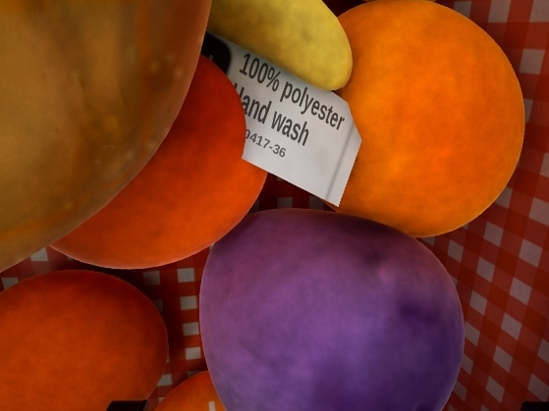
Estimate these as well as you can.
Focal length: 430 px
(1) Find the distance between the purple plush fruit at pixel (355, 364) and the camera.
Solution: Around 0.078 m.
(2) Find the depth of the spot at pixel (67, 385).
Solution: I'd estimate 0.105 m.
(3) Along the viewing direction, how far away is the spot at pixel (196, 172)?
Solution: 0.069 m, roughly.
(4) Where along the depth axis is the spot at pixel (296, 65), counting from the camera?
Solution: I'd say 0.074 m.
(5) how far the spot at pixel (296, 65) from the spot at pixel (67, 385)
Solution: That's roughly 0.092 m.
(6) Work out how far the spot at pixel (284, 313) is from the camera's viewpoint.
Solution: That's 0.080 m.
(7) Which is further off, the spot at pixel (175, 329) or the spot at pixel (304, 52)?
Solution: The spot at pixel (175, 329) is further away.
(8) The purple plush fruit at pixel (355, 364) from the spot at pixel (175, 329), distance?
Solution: About 0.083 m apart.
